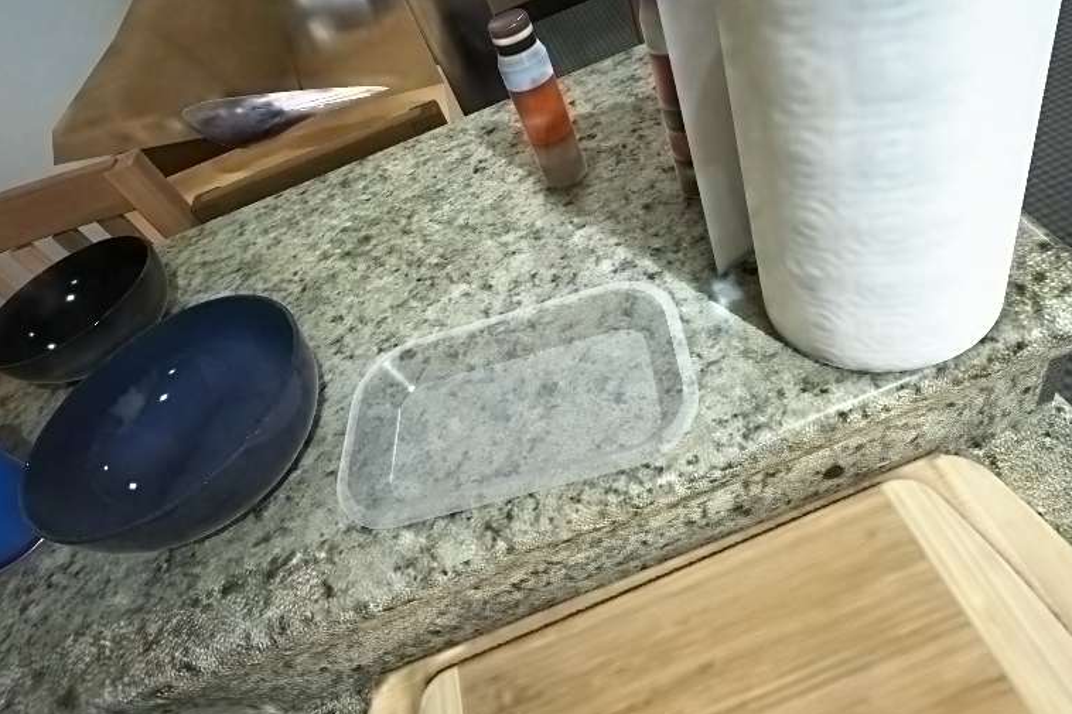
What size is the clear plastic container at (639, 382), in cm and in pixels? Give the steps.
Physical size ≈ 22.3 cm
Edges: (342, 448), (690, 356)
Apparent size = √((690 − 342)² + (448 − 356)²) = 360 px
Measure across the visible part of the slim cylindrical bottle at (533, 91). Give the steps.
Physical size ≈ 14.1 cm
Edges: (505, 11), (567, 184)
Apparent size = √((567 − 505)² + (184 − 11)²) = 184 px
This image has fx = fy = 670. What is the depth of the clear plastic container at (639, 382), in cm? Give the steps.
Depth = focal length × physical size / apparent size = 670 × 22.3 / 360 = 41.5 cm
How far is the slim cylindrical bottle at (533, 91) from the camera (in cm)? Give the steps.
Depth = focal length × physical size / apparent size = 670 × 14.1 / 184 = 51.3 cm
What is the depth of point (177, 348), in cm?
50.1
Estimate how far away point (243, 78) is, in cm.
123.7
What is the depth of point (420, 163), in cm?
67.8
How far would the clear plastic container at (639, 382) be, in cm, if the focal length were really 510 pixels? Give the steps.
Depth = focal length × physical size / apparent size = 510 × 22.3 / 360 = 31.6 cm
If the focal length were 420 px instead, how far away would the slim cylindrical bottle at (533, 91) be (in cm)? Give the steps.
Depth = focal length × physical size / apparent size = 420 × 14.1 / 184 = 32.2 cm
